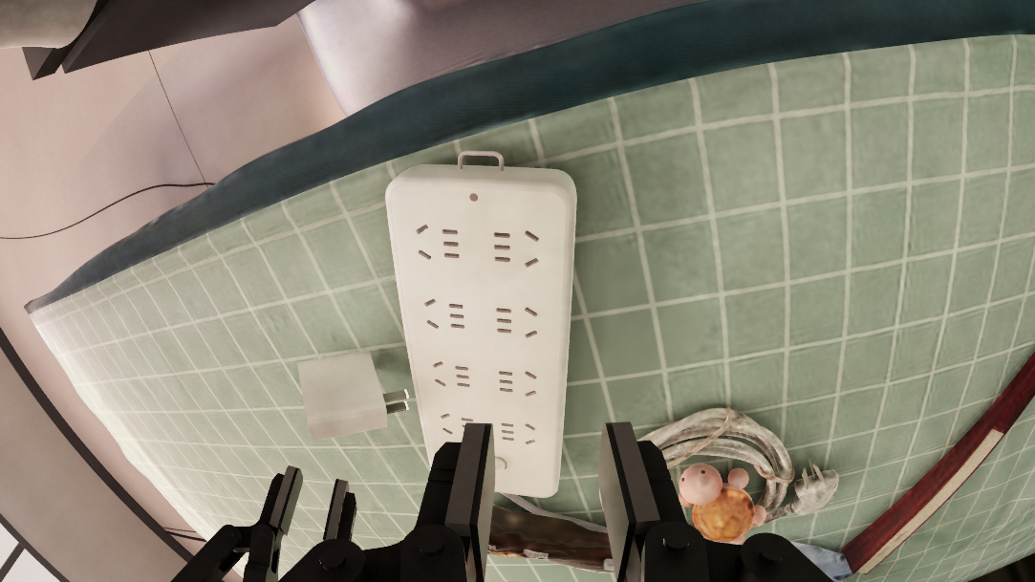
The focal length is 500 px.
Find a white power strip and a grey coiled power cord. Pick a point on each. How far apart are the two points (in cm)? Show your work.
White power strip: at (500, 274), depth ≈ 24.3 cm
Grey coiled power cord: at (723, 419), depth ≈ 29.7 cm
Offset in the image plane ≈ 16.6 cm
Depth offset = 29.7 - 24.3 = 5.4 cm
Total distance = sqrt(offset in the image plane^2 + depth offset^2) = sqrt(16.6^2 + 5.4^2) = 17.5 cm
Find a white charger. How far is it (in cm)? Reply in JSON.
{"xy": [352, 391], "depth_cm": 28.8}
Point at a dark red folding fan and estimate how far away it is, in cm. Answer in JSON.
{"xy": [937, 485], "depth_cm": 29.8}
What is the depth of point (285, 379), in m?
0.358
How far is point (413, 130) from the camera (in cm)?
24.5
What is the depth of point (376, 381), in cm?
29.8
